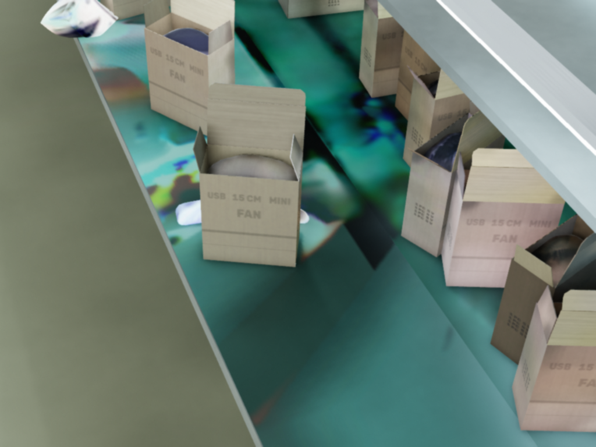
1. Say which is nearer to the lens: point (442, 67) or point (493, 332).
Point (442, 67).
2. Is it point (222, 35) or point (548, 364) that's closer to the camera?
Point (548, 364).
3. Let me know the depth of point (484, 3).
About 1.28 meters.
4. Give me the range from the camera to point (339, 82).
About 2.49 meters.
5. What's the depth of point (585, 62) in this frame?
About 1.54 meters.
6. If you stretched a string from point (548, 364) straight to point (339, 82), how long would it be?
About 1.14 meters.
